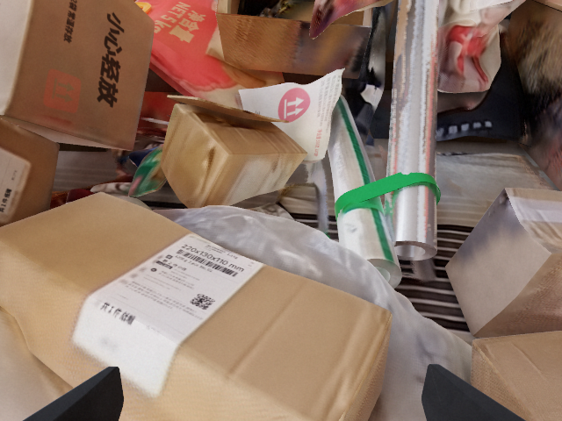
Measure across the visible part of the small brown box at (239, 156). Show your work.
Real size ≈ 18.4 cm
Edges: (162, 149), (300, 163)
Size in the image = sqrt((300 - 162)^2 + (163 - 149)^2) = 139 px
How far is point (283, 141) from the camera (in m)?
0.495
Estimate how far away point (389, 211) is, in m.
0.430
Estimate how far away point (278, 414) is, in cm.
17.9
